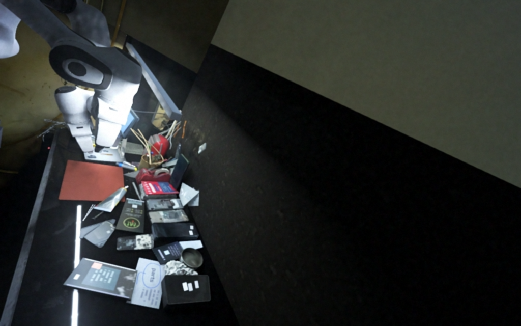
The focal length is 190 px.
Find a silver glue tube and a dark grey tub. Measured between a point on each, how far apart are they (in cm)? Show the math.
Silver glue tube: pixel (104, 206), depth ~ 74.6 cm
Dark grey tub: pixel (196, 259), depth ~ 77.9 cm
Offset in the image plane ~ 42.7 cm
Depth offset = 77.9 - 74.6 = 3.3 cm
Total distance = sqrt(offset in the image plane**2 + depth offset**2) = sqrt(42.7**2 + 3.3**2) = 42.8 cm
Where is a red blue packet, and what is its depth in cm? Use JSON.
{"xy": [165, 188], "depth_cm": 98.7}
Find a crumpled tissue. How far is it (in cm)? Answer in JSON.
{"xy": [174, 266], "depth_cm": 68.1}
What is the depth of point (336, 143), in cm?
53.5
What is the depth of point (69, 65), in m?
0.429
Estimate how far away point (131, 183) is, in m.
0.944
